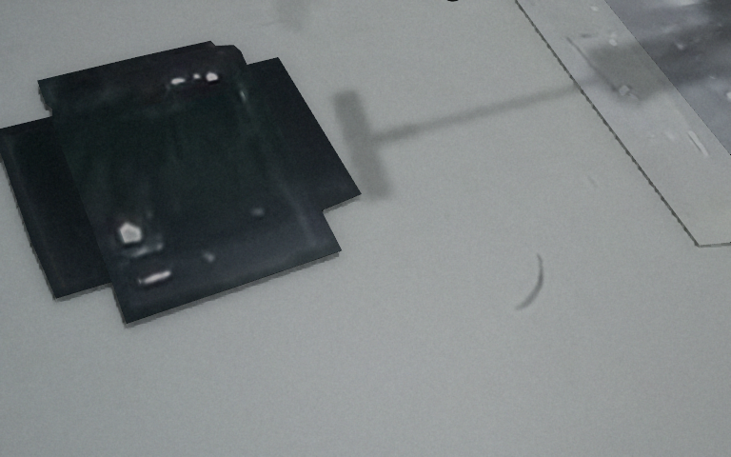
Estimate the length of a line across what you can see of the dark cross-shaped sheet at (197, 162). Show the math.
True size: about 15.0 cm
Endpoints: (23, 221), (317, 122)
Size in pixels = sqrt((317 - 23)^2 + (221 - 122)^2) = 310 px
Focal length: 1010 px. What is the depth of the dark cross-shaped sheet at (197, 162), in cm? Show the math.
Distance = focal length * true size / size in pixels = 1010 * 15.0 / 310 = 48.9 cm
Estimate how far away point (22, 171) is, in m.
0.472
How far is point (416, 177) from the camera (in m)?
0.505
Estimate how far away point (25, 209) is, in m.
0.459
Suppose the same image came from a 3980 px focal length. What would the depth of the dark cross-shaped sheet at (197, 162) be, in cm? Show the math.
Distance = focal length * true size / size in pixels = 3980 * 15.0 / 310 = 192.6 cm
